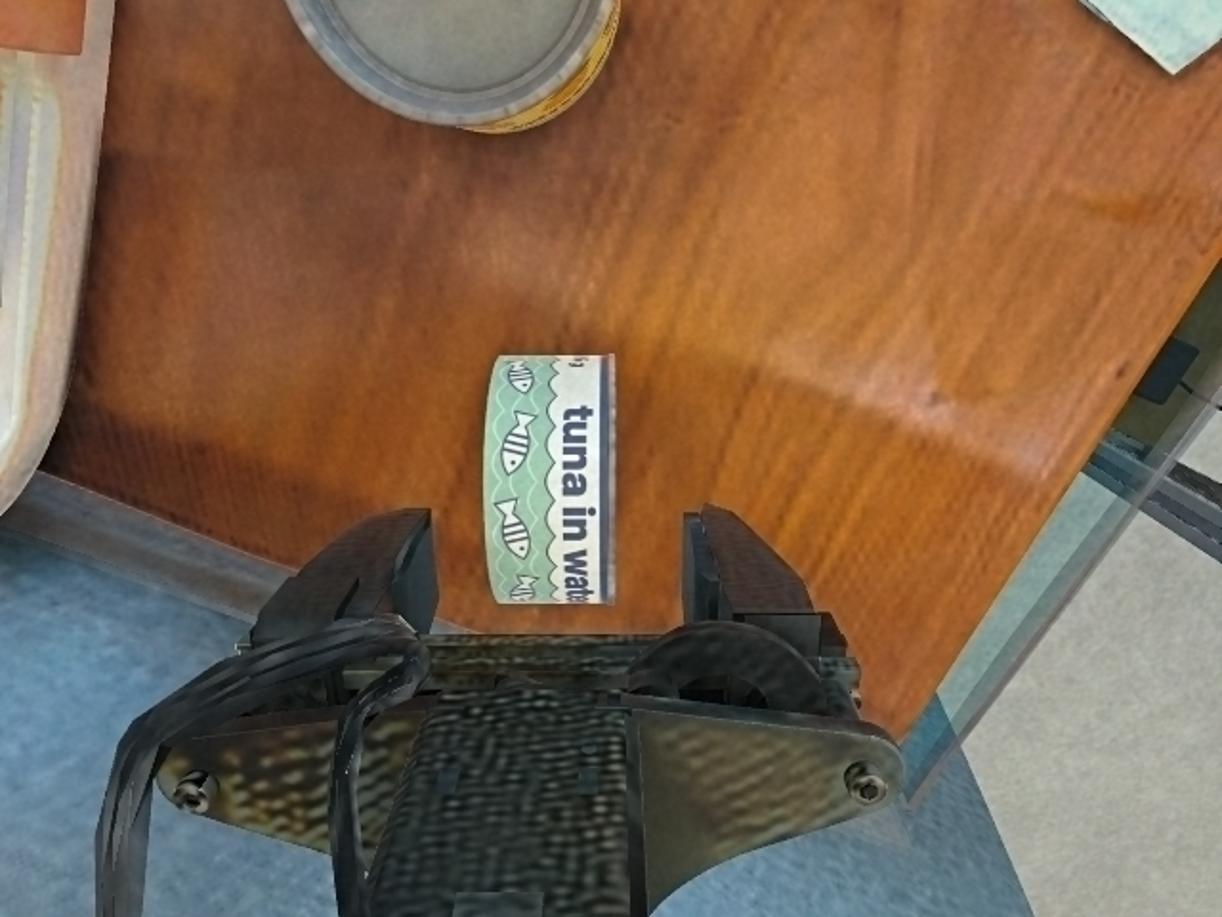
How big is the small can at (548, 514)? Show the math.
True size ≈ 6.0 cm
Edges: (548, 355), (548, 603)
Size in pixels = 603 - 355 = 248 px
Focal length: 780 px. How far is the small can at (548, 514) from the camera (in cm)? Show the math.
Distance from the camera = focal length * true size / size in pixels = 780 * 6.0 / 248 = 18.9 cm
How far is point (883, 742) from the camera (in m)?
0.104
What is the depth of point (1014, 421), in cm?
23.5
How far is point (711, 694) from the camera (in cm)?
12.6
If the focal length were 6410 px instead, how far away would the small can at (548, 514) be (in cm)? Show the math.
Distance from the camera = focal length * true size / size in pixels = 6410 * 6.0 / 248 = 155.1 cm
